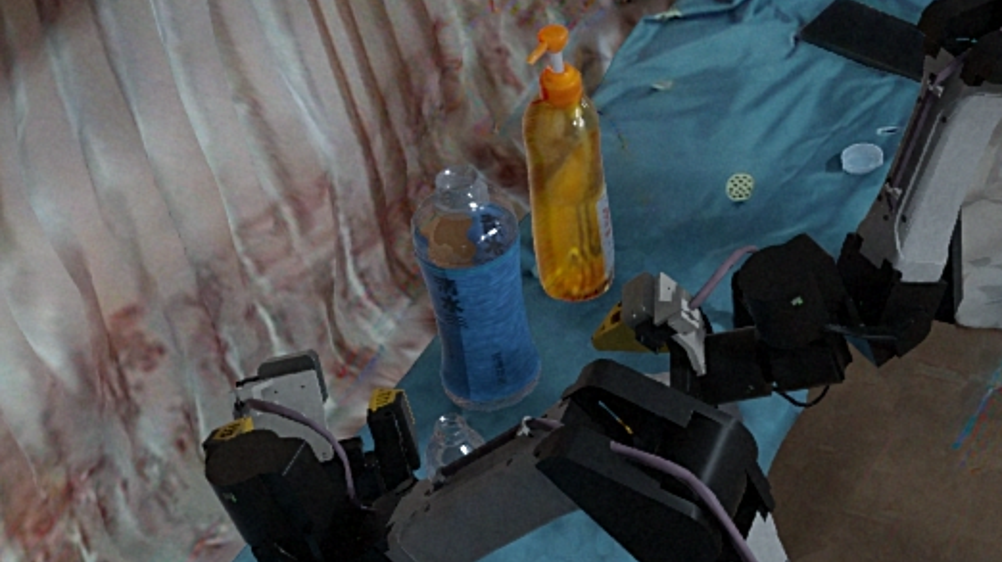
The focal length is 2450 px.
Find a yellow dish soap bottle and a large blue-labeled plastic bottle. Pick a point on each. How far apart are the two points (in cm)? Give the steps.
Yellow dish soap bottle: at (565, 234), depth: about 219.7 cm
Large blue-labeled plastic bottle: at (469, 298), depth: about 206.1 cm
Offset in the image plane: about 9.5 cm
Depth offset = 219.7 - 206.1 = 13.6 cm
Distance = sqrt(offset in the image plane^2 + depth offset^2) = sqrt(9.5^2 + 13.6^2) = 16.6 cm
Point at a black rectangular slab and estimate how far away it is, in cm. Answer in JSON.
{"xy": [835, 23], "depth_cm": 254.6}
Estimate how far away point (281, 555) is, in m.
1.650
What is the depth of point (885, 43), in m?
2.511
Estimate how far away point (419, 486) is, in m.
1.646
